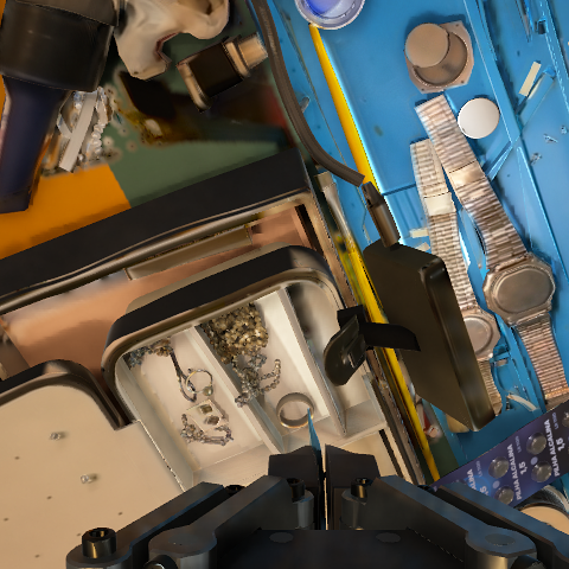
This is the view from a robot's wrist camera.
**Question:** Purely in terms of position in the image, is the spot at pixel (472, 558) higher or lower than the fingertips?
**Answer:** lower

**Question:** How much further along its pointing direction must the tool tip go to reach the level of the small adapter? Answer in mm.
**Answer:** 106

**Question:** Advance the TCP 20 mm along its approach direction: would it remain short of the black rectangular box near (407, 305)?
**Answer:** yes

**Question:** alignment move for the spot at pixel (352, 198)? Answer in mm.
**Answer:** right by 24 and up by 91

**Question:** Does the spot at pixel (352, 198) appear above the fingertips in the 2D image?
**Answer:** yes

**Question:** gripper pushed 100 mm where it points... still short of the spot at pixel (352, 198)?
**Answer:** yes

